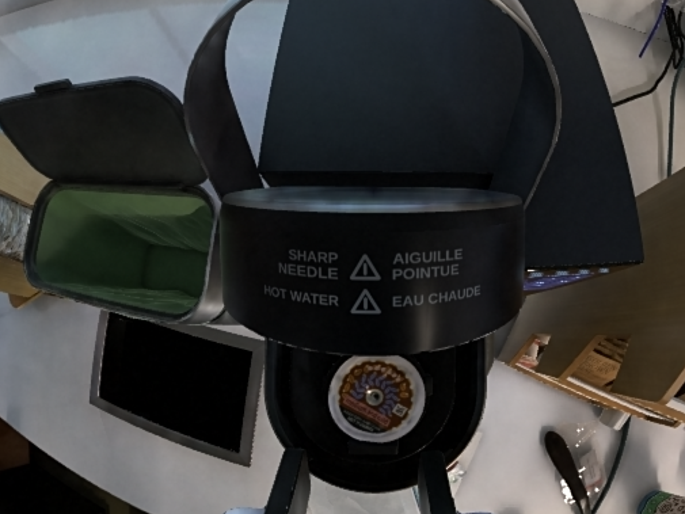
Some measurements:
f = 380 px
Using the gripper's own axes, the move from the fingertips to the black coffee maker seen at column 482, row 134 is 5.8 cm right, 11.2 cm up and 9.2 cm forward.
Taken left-right from the claw, the black spoon seen at column 555, row 444 is located 24.1 cm right.
The gap from the gripper tips to point column 666, row 312 is around 20.0 cm.
In image space, the end effector points at point column 191, row 202 after moving up.
Moving straight along its axis, the tool tip reaches the level of the black spoon seen at column 555, row 444 after 26.3 cm.
